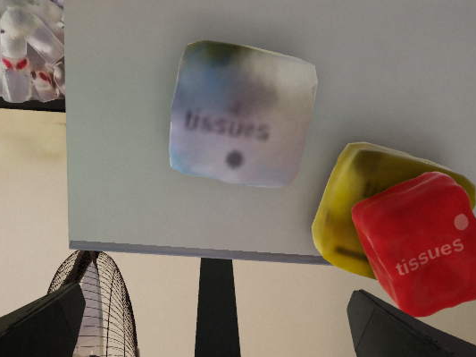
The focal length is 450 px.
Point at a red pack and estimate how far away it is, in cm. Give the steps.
Pixel: (439, 225)
Edge pixels: (401, 183), (455, 306)
Apparent size = sqrt((455 - 401)^2 + (306 - 183)^2) = 134 px
Actual size: about 9.1 cm
Distance = focal length * actual size / apparent size = 450 * 9.1 / 134 = 30.6 cm
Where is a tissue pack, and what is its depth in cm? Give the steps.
Pixel: (225, 133)
Edge pixels: (172, 101), (308, 127)
Apparent size = sqrt((308 - 172)^2 + (127 - 101)^2) = 138 px
Actual size: about 10.4 cm
Distance = focal length * actual size / apparent size = 450 * 10.4 / 138 = 33.9 cm
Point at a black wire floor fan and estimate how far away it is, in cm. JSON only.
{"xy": [93, 327], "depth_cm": 76.6}
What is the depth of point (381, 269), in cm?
32.7
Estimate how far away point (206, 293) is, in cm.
63.2
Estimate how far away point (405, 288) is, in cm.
30.7
